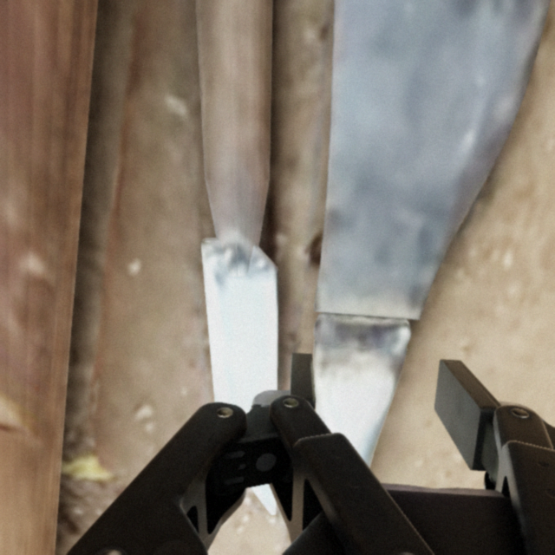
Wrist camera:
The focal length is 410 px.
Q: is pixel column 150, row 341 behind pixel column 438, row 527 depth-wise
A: yes
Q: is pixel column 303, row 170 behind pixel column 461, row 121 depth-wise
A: yes
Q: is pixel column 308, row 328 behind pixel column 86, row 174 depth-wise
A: yes
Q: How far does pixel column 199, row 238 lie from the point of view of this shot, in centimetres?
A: 18.0
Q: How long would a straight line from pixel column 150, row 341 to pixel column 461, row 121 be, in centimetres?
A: 16.1
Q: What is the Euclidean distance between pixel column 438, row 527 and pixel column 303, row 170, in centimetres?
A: 12.8
